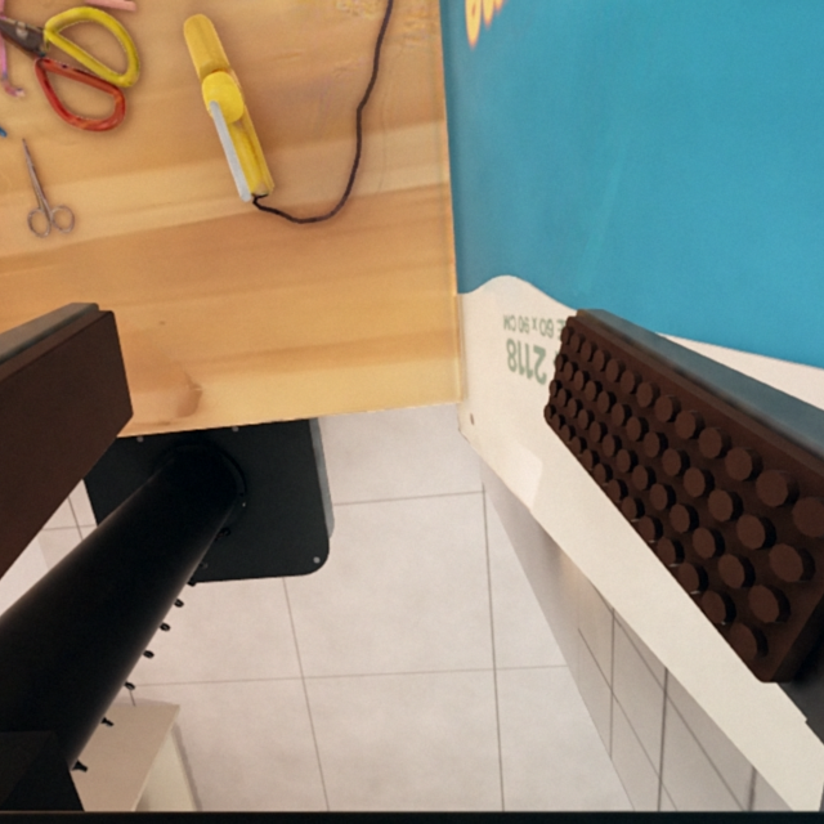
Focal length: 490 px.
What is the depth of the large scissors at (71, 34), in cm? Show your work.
Real size: about 8.0 cm
Endpoints: (33, 68), (99, 10)
Size in the image = sqrt((99 - 33)^2 + (68 - 10)^2) = 88 px
Depth = focal length * real size / size in the image = 490 * 8.0 / 88 = 44.5 cm
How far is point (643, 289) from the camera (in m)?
0.223
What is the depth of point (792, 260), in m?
0.153
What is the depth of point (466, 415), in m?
0.525
